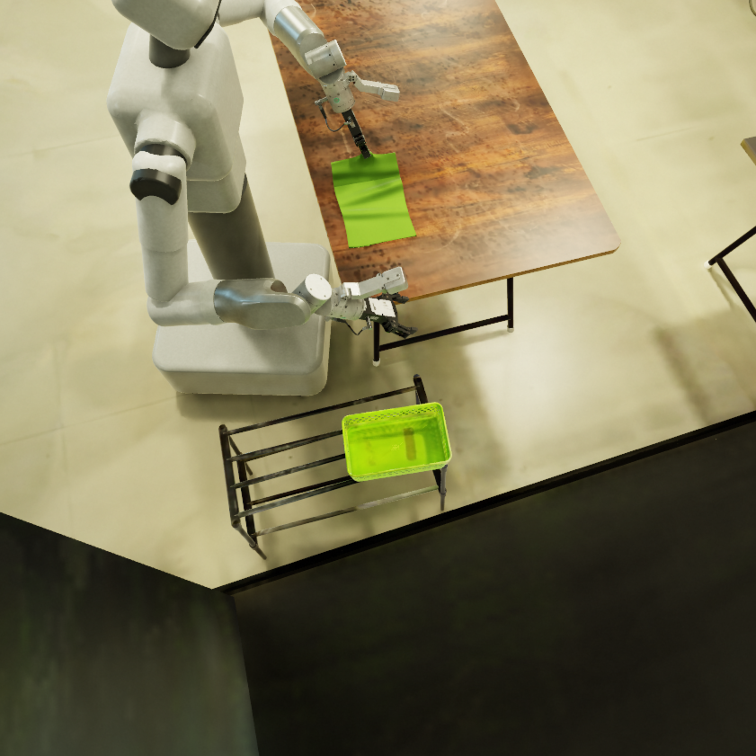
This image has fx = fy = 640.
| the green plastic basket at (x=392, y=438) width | 17 centimeters. |
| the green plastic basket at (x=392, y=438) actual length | 27 centimeters. |
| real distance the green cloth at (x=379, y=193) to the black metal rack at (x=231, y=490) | 85 centimeters. |
